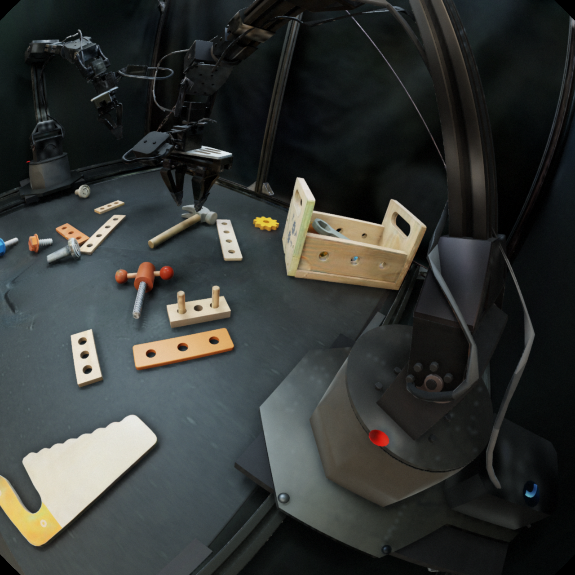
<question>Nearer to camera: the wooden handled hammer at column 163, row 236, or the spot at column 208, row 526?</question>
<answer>the spot at column 208, row 526</answer>
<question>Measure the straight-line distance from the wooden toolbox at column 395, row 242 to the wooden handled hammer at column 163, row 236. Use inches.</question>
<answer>Roughly 16.2 in.</answer>
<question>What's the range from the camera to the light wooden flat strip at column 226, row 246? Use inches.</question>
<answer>The depth is 17.7 in.</answer>
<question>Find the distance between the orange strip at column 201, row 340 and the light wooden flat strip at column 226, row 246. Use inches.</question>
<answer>approx 8.3 in</answer>
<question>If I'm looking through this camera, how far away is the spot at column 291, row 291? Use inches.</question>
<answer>The camera is 15.6 in from the spot at column 291, row 291.</answer>
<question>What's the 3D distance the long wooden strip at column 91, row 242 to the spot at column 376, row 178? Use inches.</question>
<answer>Approximately 22.4 in.</answer>
